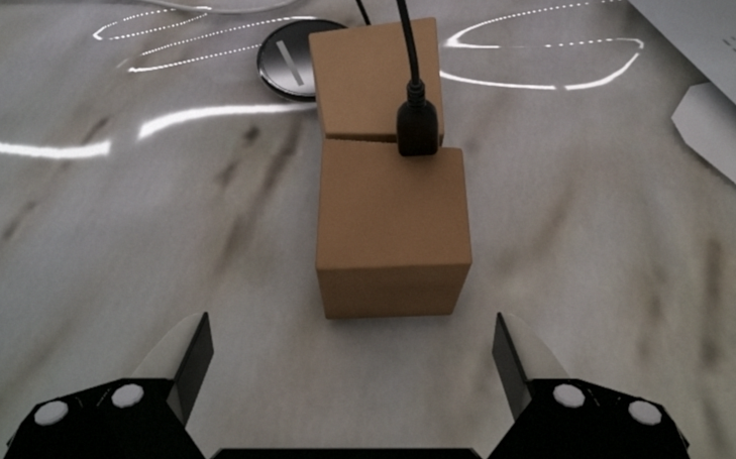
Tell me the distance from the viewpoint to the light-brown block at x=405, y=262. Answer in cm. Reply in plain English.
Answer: The depth is 19.2cm.
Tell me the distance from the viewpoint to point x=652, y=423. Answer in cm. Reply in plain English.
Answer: The depth is 11.5cm.
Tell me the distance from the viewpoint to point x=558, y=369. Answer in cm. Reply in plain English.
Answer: The depth is 14.0cm.
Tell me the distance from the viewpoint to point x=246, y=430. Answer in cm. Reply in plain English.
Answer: The depth is 21.6cm.
